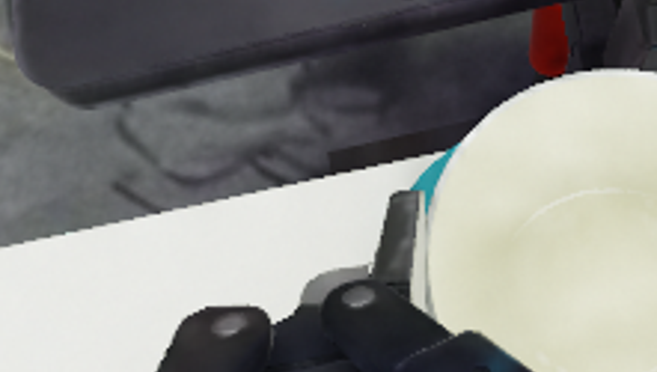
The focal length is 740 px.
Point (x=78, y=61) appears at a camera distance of twenty-five centimetres.
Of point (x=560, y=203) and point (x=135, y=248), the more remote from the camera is point (x=135, y=248).
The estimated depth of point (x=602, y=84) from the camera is sixteen centimetres.
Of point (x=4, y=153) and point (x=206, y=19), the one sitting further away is point (x=4, y=153).
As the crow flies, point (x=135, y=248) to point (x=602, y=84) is fifteen centimetres.
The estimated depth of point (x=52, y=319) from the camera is twenty-four centimetres.
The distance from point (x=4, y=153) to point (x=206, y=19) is one hundred four centimetres.
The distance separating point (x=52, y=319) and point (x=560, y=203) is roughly sixteen centimetres.
